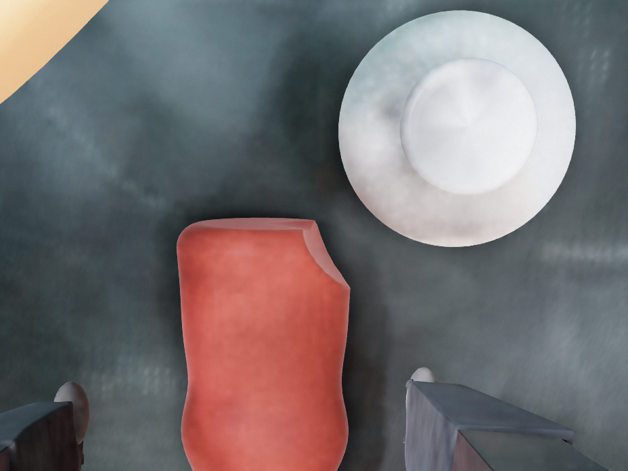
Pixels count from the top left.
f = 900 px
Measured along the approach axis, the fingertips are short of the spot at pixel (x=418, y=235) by 6 millimetres.
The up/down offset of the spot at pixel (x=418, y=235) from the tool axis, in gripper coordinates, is 28 millimetres up.
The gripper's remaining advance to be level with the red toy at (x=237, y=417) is 13 millimetres.
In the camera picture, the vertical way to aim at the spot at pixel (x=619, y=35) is up.
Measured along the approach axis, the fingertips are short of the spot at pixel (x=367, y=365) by 38 millimetres.
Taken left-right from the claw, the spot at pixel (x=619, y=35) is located 66 millimetres to the right.
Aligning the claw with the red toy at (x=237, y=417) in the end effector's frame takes 3 millimetres to the left and 6 millimetres down.
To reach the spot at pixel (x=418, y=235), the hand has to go right.
